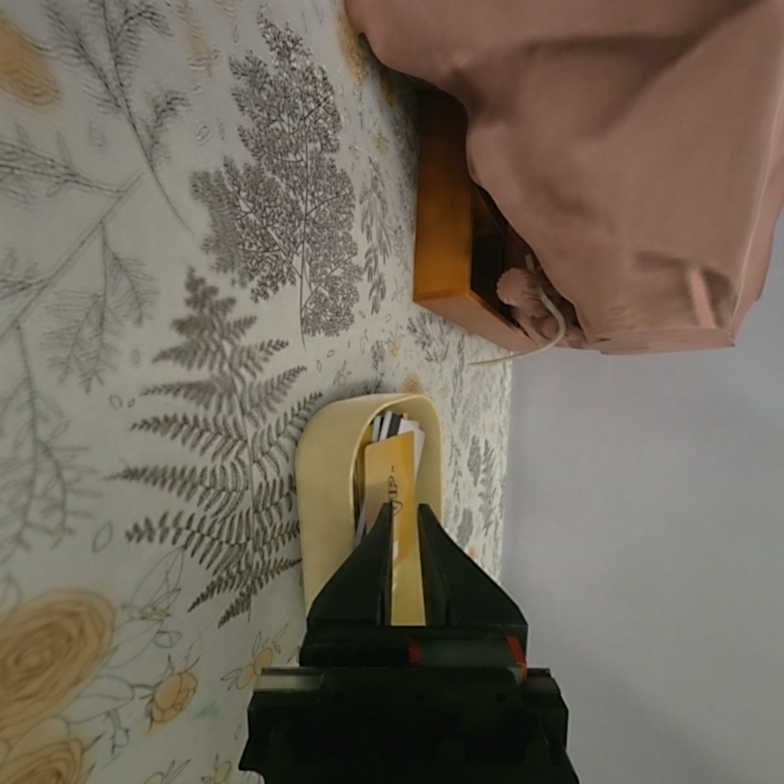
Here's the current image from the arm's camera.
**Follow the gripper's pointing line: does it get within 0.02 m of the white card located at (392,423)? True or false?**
false

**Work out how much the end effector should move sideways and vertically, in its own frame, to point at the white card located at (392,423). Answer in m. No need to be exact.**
0.01 m to the left, 0.05 m up

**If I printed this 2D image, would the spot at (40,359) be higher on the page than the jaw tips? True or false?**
true

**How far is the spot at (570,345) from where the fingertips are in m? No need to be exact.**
~0.21 m

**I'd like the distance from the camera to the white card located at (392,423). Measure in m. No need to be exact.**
~0.19 m

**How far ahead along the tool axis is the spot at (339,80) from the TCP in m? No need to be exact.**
~0.05 m

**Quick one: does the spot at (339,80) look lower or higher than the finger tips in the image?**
higher

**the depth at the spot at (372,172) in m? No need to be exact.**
~0.22 m

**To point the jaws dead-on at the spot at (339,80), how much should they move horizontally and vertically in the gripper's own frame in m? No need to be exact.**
0.04 m to the left, 0.26 m up

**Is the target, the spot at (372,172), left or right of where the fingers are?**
left

